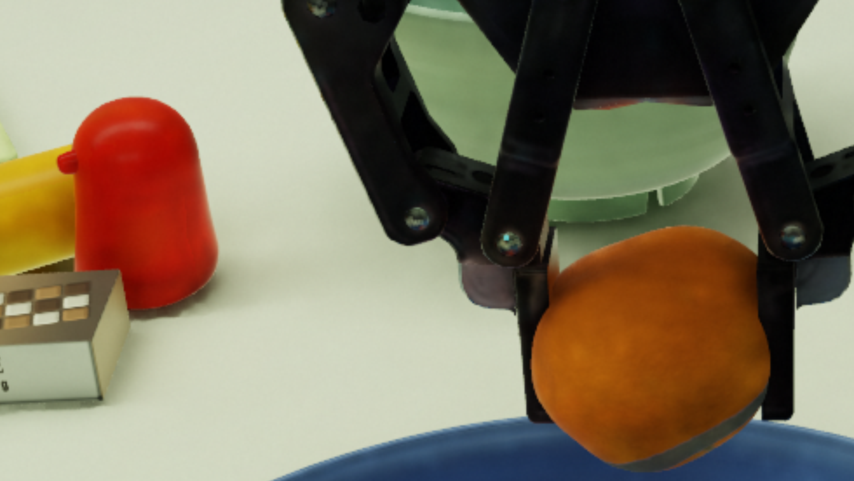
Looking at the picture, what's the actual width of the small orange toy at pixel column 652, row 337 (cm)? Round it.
5 centimeters.
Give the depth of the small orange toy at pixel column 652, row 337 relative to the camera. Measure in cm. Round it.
46 centimeters.
